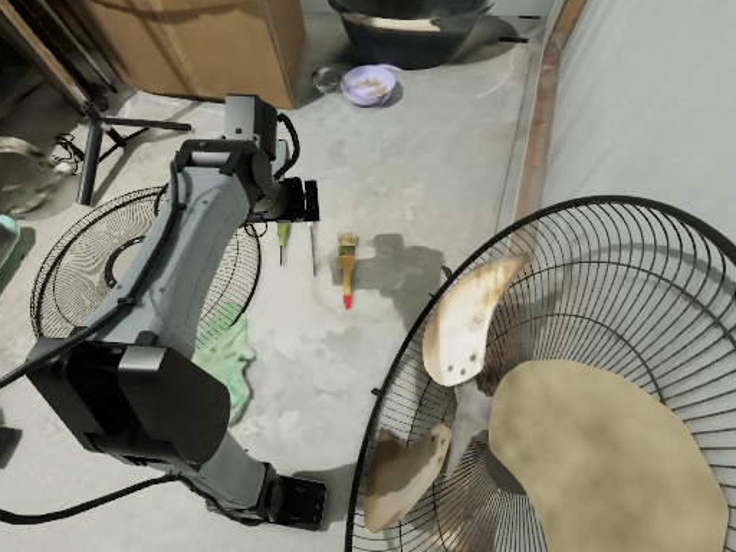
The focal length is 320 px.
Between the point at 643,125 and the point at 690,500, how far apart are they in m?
0.450

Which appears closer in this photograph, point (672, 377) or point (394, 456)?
point (672, 377)

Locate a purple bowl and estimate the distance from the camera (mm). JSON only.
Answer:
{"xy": [357, 89], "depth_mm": 1080}

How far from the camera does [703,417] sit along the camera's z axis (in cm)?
23.0

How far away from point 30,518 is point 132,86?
1351mm

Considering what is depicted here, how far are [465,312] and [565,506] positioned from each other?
11.06 inches

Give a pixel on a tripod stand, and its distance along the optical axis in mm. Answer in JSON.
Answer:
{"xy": [92, 147], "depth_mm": 870}

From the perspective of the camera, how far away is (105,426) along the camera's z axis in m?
0.222

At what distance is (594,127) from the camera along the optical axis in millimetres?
622

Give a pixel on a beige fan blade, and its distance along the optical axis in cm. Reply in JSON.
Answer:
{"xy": [590, 453], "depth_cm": 25.9}

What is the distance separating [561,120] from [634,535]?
0.917m

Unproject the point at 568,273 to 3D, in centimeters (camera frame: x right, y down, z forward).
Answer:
(32.4, 0.4, 53.2)

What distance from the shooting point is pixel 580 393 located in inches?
11.12

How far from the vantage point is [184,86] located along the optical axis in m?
1.067

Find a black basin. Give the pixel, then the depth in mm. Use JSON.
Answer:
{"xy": [403, 35], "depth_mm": 1018}

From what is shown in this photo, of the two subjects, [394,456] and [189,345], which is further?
[394,456]

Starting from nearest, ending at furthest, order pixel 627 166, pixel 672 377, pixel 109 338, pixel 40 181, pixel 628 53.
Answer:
pixel 109 338, pixel 672 377, pixel 627 166, pixel 628 53, pixel 40 181

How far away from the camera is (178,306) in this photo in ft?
0.775

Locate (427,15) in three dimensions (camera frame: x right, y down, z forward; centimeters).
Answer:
(20.3, -89.9, 119.0)

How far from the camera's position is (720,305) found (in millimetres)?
251

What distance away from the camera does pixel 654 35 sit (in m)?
0.502
